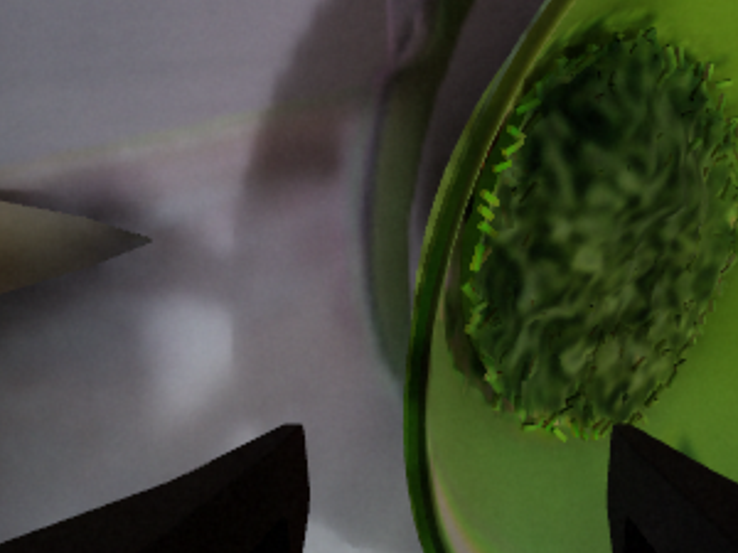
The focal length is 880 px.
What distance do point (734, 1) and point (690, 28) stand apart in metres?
0.01

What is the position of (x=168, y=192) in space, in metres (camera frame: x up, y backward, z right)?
(0.015, -0.166, -0.036)

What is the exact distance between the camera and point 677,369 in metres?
0.25

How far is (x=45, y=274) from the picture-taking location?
5.53 inches

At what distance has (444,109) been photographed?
0.19 meters

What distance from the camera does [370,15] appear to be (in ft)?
0.58

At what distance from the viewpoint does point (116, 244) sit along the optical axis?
0.476 feet

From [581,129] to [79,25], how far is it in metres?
0.10

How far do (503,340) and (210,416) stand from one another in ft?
0.21

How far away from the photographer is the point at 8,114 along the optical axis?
0.487ft

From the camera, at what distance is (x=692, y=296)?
23.9cm

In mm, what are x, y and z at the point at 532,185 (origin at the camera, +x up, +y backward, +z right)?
(20, -189, 36)

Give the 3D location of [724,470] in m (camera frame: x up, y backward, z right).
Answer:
(-0.055, -0.238, 0.101)

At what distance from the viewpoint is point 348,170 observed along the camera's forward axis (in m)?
0.18

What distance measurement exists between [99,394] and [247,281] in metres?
0.04

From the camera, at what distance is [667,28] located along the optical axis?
7.95 inches

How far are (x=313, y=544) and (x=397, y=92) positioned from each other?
107mm
